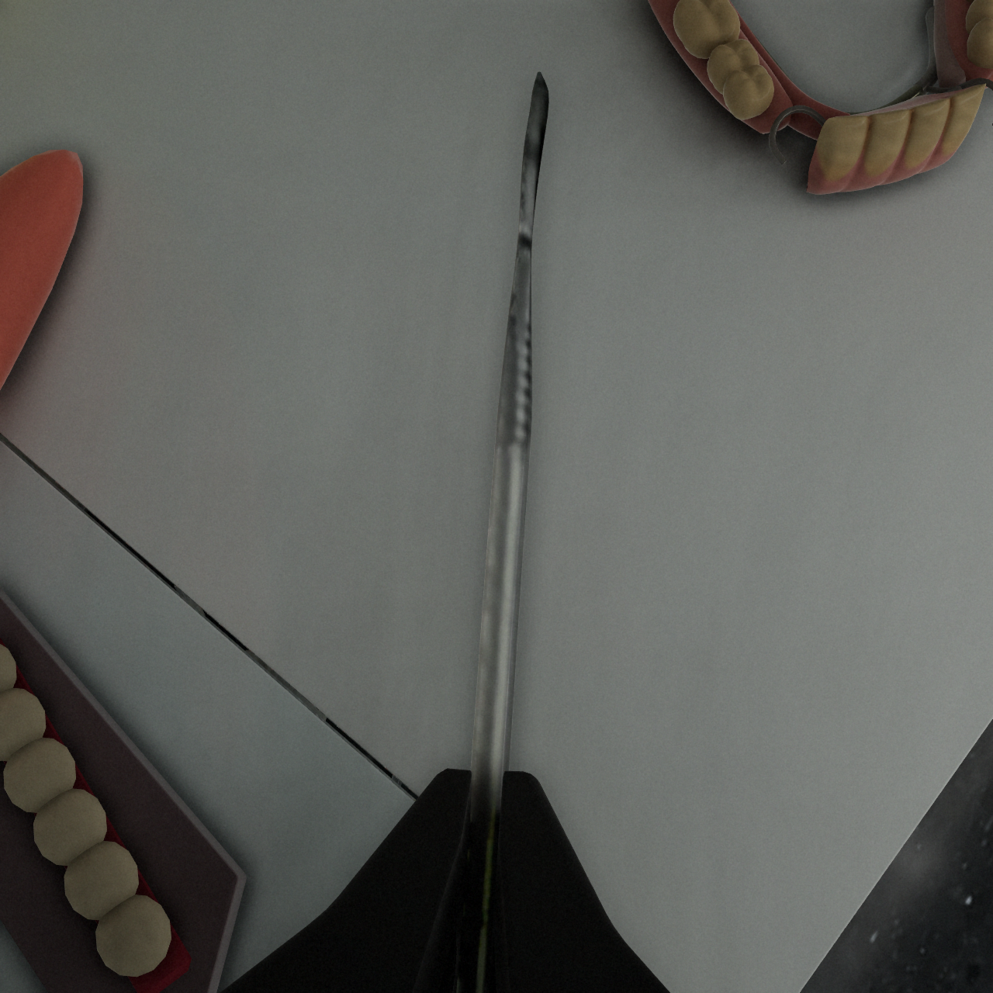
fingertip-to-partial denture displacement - 3.0 cm to the right; 6.7 cm up; 8.5 cm forward
